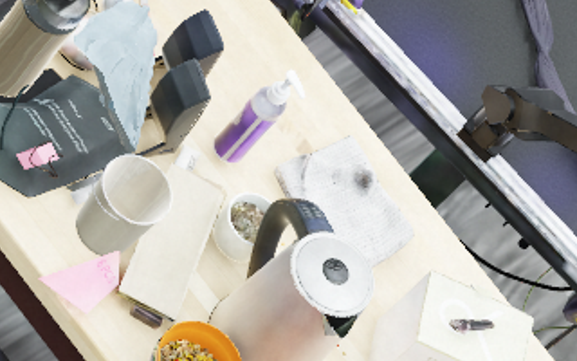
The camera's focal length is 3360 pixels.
The distance between the camera and the silver electric kettle @ x=276, y=352 comes out to 4.31 metres.
The point at x=293, y=60 appears at a camera distance of 4.69 metres.
From where the picture was taken, the container @ x=109, y=210 is about 4.30 metres away.
The point at x=365, y=230 is at a depth of 4.56 metres.
Measured from the camera, the point at x=60, y=161 is 4.39 metres away.
